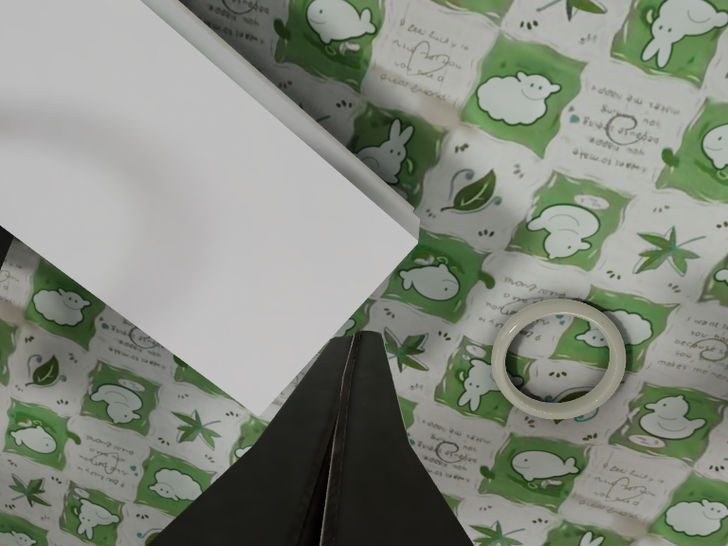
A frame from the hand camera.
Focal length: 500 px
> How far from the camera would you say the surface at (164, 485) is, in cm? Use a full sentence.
Measured from the camera, the surface at (164, 485) is 34.3 cm away.
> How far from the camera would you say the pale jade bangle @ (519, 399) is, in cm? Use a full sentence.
Measured from the camera, the pale jade bangle @ (519, 399) is 26.7 cm away.
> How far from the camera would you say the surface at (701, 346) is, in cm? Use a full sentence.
Measured from the camera, the surface at (701, 346) is 25.3 cm away.
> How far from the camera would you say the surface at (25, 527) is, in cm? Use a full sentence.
Measured from the camera, the surface at (25, 527) is 37.6 cm away.
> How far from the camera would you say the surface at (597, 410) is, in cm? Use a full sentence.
Measured from the camera, the surface at (597, 410) is 27.4 cm away.
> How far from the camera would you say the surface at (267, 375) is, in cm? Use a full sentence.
Measured from the camera, the surface at (267, 375) is 19.8 cm away.
